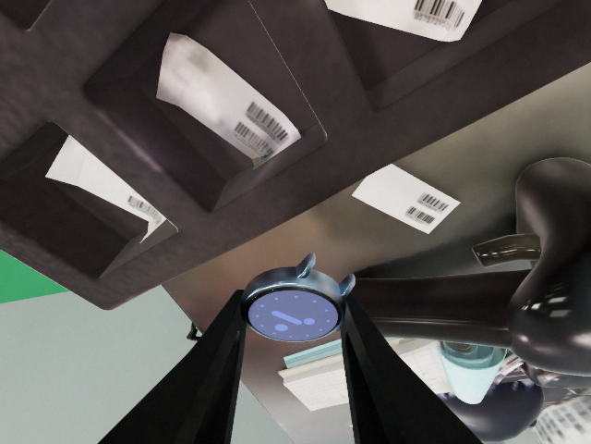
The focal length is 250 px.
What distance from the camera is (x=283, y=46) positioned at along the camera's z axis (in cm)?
7.4

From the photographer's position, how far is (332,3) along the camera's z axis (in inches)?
3.52

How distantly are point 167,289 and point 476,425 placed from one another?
0.372 m

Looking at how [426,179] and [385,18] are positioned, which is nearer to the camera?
[385,18]

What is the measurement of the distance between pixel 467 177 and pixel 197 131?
149 mm

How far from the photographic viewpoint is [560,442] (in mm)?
331

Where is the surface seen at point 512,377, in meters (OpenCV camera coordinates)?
(0.252, 0.181, 0.292)

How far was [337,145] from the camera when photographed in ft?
0.295

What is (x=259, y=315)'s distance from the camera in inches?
3.65

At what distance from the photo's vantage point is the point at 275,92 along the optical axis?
10.8 centimetres

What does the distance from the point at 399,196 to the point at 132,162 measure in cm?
13.5

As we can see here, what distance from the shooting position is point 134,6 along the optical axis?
0.226 feet

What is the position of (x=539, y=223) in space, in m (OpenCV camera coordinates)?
(0.127, 0.001, 0.130)

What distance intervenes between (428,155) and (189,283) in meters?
0.189

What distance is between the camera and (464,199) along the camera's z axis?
6.05 inches

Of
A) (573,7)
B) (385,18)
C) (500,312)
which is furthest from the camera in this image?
(500,312)

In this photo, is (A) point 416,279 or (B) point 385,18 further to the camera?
(A) point 416,279
